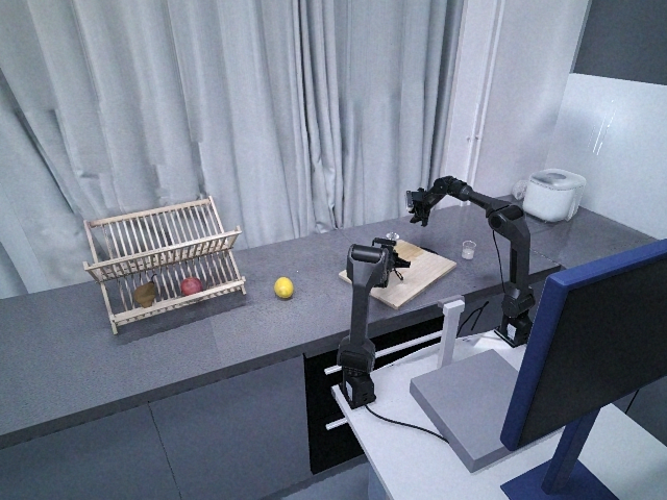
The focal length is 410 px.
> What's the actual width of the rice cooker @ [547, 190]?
The width of the rice cooker @ [547, 190] is about 33 cm.
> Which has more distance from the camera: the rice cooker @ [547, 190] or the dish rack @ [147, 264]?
Of the dish rack @ [147, 264] and the rice cooker @ [547, 190], the one sitting further away is the rice cooker.
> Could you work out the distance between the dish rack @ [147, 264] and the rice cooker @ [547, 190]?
The estimated distance from the rice cooker @ [547, 190] to the dish rack @ [147, 264] is 168 cm.
